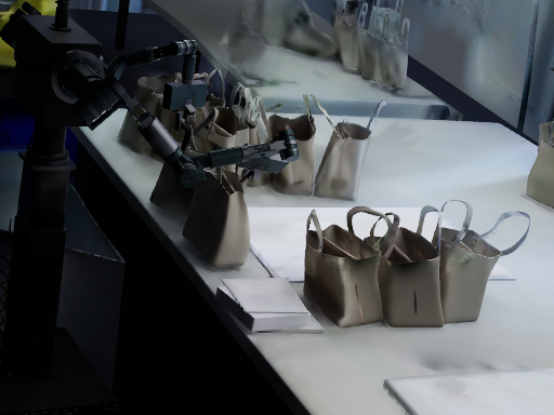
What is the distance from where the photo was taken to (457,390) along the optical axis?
153.04 inches

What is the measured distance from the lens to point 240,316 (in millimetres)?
4090

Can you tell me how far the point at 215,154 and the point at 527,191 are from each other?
1954mm

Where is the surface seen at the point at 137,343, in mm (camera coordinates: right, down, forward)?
(-520, 508, 5098)

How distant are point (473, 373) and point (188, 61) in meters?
1.407

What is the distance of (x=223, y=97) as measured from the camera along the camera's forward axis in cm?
529.3

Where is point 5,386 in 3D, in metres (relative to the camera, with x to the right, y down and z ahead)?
(-0.896, 0.592, 4.503)

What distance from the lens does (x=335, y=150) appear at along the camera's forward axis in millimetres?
5171

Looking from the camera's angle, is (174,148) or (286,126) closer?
(174,148)

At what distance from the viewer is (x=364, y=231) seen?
4.939 m

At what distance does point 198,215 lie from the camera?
178.67 inches

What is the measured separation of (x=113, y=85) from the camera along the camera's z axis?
12.794ft

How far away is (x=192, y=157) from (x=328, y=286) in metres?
0.581

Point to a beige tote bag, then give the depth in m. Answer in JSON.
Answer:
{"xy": [228, 235], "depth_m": 4.398}

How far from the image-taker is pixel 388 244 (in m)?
4.204

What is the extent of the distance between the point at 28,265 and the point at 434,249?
51.33 inches

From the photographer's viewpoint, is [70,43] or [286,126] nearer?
[70,43]

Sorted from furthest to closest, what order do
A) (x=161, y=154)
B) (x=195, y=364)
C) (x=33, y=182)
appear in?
(x=195, y=364) > (x=33, y=182) > (x=161, y=154)
